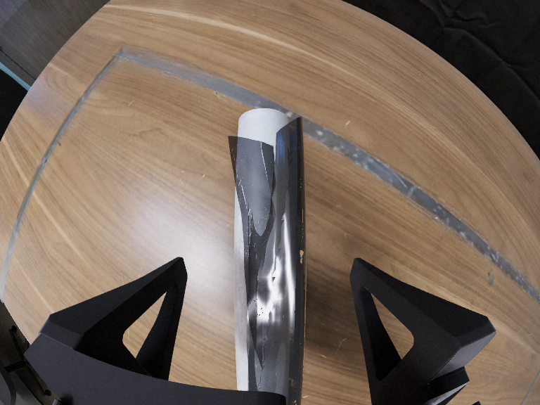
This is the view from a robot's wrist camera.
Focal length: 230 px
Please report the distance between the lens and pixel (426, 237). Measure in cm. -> ~21.0 cm
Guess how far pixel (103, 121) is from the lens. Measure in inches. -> ~9.0 in
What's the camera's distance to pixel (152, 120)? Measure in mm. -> ~228 mm
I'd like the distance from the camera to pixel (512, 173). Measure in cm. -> ~22.8 cm
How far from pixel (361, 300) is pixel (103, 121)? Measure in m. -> ~0.318 m
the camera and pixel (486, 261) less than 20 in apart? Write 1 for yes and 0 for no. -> 1
